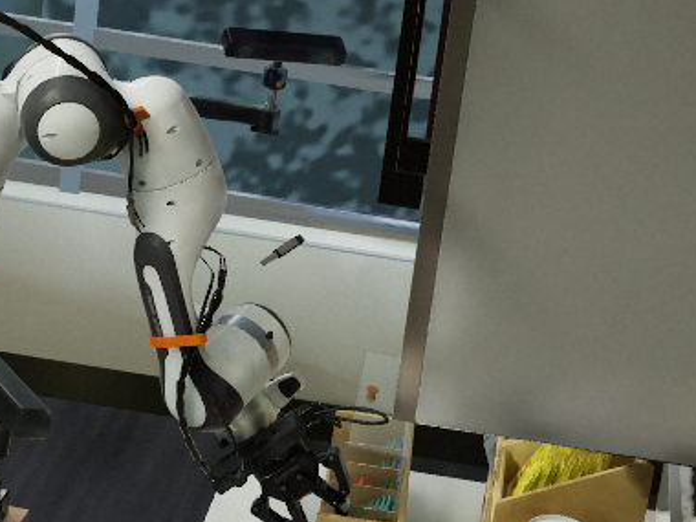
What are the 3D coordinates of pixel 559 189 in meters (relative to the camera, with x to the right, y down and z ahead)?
(0.170, -0.057, 1.928)

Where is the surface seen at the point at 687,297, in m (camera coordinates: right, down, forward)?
(0.275, 0.030, 1.943)

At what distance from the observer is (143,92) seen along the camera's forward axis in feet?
9.03

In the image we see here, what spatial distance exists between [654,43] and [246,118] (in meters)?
1.50

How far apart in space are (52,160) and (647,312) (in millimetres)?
948

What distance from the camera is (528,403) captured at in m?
1.99

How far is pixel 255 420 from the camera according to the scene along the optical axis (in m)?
2.97

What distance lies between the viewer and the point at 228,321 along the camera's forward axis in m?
2.91

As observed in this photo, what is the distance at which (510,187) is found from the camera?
1932 mm

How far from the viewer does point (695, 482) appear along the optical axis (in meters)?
3.01

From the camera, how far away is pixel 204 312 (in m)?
2.82

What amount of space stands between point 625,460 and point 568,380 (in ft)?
2.49

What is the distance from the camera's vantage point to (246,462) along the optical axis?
292.3cm

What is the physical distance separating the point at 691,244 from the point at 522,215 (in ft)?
0.45

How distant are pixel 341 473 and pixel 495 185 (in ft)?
3.71

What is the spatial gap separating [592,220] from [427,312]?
0.510ft

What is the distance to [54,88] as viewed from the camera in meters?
2.67

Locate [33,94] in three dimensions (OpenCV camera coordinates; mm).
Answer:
(-349, -185, 2677)
